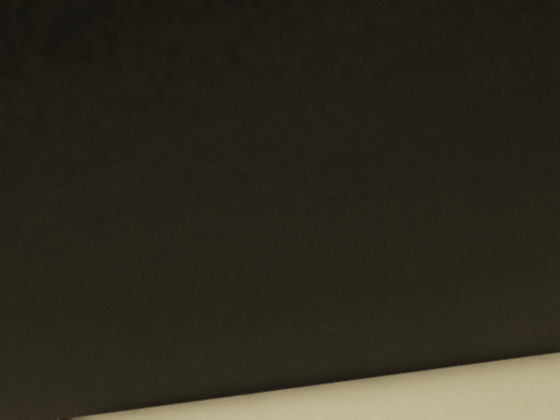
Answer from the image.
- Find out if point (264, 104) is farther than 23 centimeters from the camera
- no
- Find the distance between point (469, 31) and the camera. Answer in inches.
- Roughly 6.1 inches from the viewpoint.
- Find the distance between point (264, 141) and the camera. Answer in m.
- Roughly 0.166 meters from the viewpoint.
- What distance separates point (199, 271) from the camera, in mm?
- Close to 191 millimeters.
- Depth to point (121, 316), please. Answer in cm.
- 19.8 centimeters.
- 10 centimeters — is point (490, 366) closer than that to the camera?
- no
